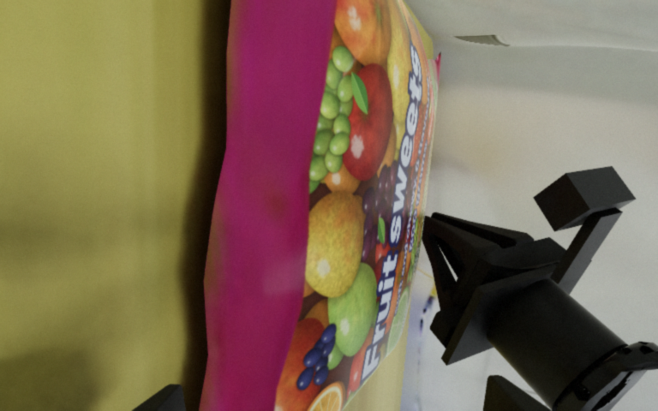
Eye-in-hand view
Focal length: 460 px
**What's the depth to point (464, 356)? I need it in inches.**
11.7

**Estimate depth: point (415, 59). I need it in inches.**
8.1

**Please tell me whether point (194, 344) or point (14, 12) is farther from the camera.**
point (194, 344)

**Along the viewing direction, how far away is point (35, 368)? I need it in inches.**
3.8

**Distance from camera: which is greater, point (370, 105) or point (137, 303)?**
point (370, 105)

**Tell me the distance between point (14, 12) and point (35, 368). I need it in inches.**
2.8

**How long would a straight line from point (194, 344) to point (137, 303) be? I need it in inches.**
1.3

